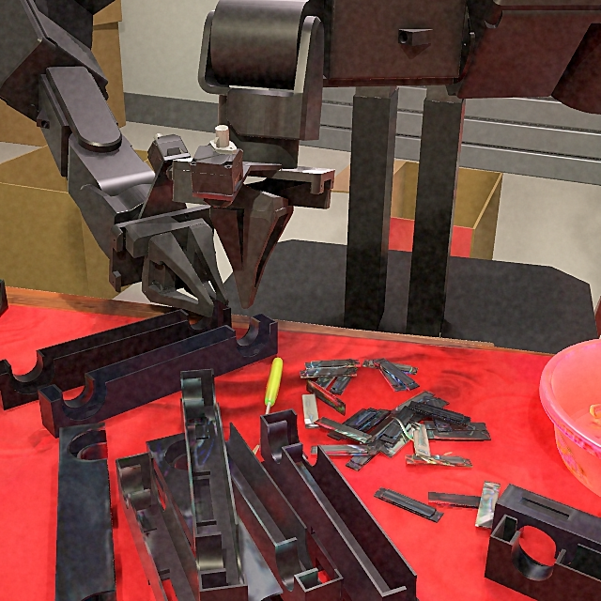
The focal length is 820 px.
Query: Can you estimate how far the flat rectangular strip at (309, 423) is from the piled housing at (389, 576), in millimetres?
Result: 181 millimeters
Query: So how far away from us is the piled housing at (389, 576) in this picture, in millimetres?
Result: 408 millimeters
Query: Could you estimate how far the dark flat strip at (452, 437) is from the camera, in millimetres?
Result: 564 millimeters
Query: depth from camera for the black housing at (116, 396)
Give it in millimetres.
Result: 582 millimeters
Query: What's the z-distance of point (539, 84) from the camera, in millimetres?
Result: 631 millimeters
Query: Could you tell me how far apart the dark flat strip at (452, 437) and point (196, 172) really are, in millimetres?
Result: 251 millimeters
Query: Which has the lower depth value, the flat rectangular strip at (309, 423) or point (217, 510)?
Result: point (217, 510)
